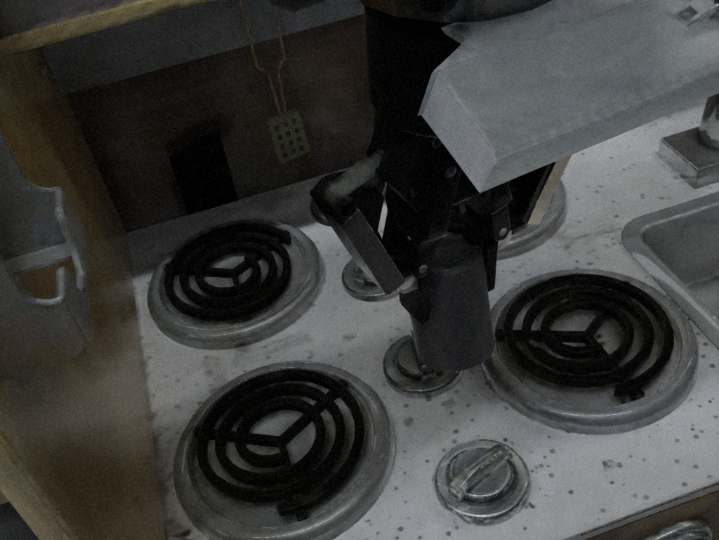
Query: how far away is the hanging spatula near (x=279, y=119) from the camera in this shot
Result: I'd say 587 millimetres.
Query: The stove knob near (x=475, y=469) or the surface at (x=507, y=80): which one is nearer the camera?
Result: The surface at (x=507, y=80), by the look of it.
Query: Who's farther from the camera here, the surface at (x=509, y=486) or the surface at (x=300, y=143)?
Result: Probably the surface at (x=300, y=143).
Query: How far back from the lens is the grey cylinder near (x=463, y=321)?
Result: 416 millimetres.
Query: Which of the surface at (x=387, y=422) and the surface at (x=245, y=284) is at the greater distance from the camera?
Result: That would be the surface at (x=245, y=284).
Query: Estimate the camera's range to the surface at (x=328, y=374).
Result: I'd say 512 millimetres.
